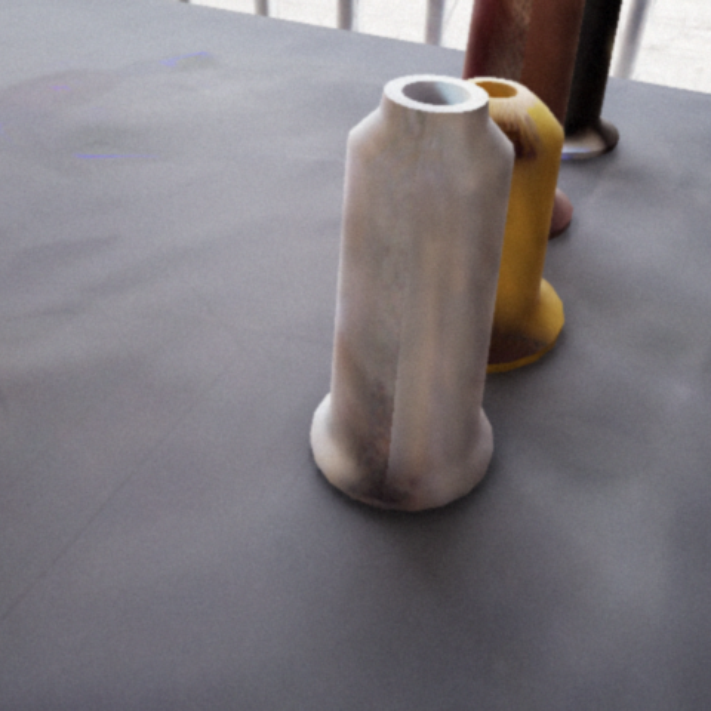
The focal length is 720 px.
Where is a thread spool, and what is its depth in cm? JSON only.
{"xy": [419, 188], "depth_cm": 15.7}
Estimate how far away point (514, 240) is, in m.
0.248
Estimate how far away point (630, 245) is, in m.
0.349
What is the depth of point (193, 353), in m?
0.267
